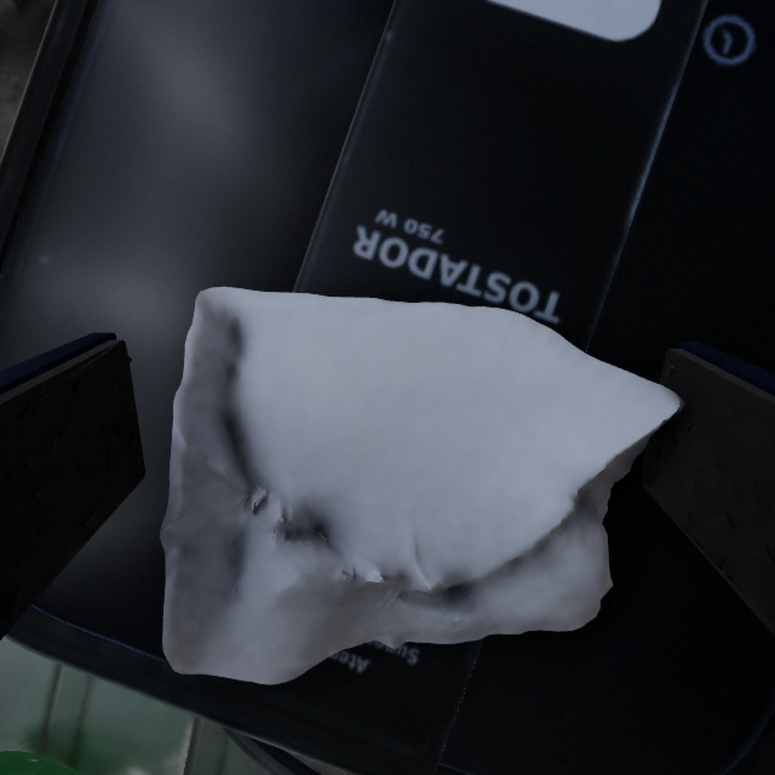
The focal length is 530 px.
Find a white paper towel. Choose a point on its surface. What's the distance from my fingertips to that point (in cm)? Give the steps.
Where the fingertips would meet: at (394, 414), depth ≈ 9.1 cm
White paper towel: at (356, 512), depth ≈ 9.0 cm
Ahead = object depth - fingertip depth = 9.0 - 9.1 = -0.1 cm
Right of the fingertips ≈ -0.6 cm
Down from the fingertips ≈ 1.6 cm
Distance = sqrt(ahead^2 + right^2 + down^2) = sqrt((-0.1)^2 + (-0.6)^2 + 1.6^2) = 1.7 cm
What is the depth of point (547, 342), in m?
0.088
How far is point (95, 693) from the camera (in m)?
0.192
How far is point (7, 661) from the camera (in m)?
0.192
